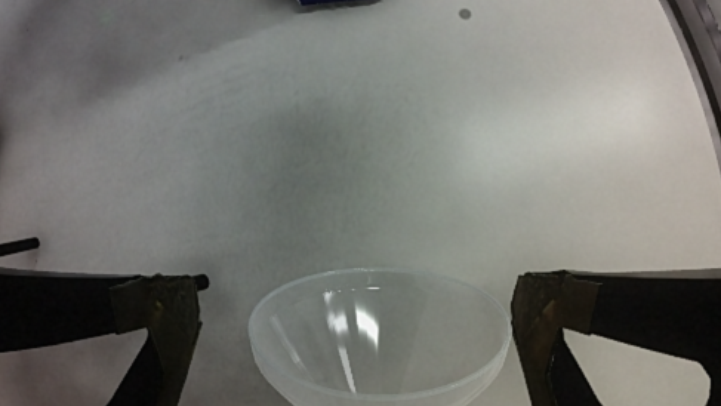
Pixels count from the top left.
the clear funnel fingertip range	28 millimetres
the spot at (122, 217) alignment move from the tool axis	95 millimetres to the left / 5 millimetres up
fingertips to the black tripod stand at (2, 251)	159 millimetres
side shift to align with the spot at (366, 145)	3 millimetres to the right
the spot at (366, 145) vertical alignment error from the gripper's centerline, hand camera	33 millimetres up
the spot at (366, 145) forward offset from the jaw tips along the tool axis	44 millimetres
